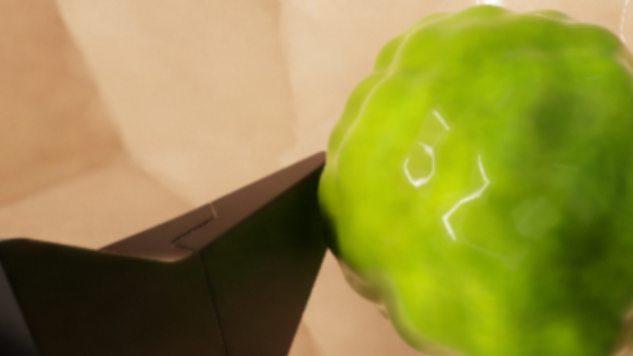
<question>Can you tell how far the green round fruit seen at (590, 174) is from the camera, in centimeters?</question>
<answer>5.5 cm</answer>
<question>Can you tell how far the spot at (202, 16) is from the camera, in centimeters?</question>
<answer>15.1 cm</answer>
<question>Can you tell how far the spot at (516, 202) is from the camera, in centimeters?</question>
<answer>5.8 cm</answer>
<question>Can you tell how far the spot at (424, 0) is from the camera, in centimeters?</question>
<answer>15.2 cm</answer>
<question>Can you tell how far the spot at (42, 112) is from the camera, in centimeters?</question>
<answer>14.1 cm</answer>
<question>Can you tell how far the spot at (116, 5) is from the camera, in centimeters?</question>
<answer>14.4 cm</answer>
